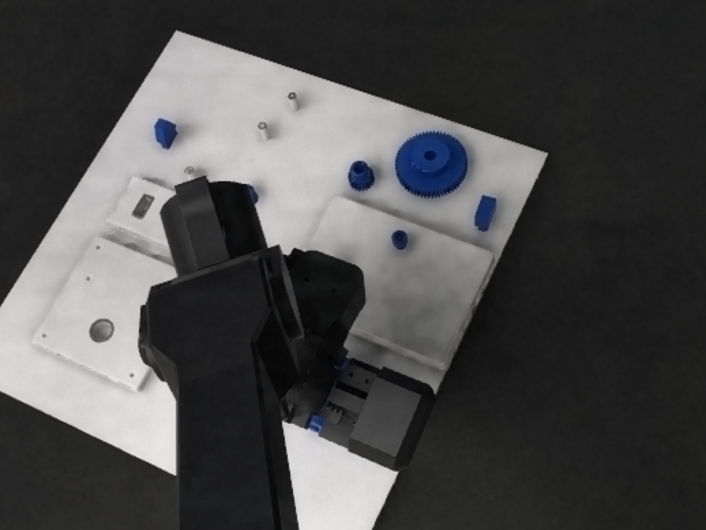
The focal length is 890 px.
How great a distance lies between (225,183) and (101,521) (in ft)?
1.077

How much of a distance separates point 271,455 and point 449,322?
39.2 cm

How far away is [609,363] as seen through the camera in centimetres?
70.3

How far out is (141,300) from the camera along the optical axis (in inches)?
30.13

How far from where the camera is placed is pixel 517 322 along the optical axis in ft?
2.391

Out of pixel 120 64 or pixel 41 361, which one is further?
pixel 120 64

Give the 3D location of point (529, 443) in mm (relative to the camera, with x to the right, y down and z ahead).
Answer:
(137, 139, 683)

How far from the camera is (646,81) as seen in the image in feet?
2.667

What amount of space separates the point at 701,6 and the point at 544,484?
470mm

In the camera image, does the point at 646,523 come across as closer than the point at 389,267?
Yes

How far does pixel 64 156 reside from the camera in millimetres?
861

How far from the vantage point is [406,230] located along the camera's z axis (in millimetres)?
755

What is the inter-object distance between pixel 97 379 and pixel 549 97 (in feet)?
1.534

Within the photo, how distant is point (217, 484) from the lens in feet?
1.080

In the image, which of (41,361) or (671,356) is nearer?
(671,356)

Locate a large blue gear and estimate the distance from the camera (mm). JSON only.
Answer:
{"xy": [446, 165], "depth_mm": 772}

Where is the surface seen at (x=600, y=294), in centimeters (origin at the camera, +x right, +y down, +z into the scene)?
(20.2, 2.5, 73.0)

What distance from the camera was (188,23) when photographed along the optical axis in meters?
0.910
